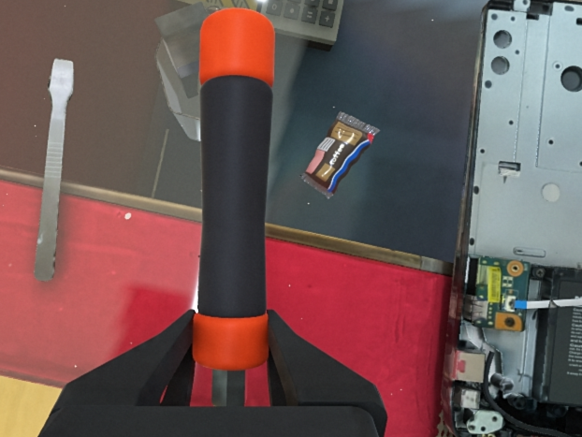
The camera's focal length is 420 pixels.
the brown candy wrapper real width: 2.1 cm
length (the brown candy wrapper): 4.5 cm
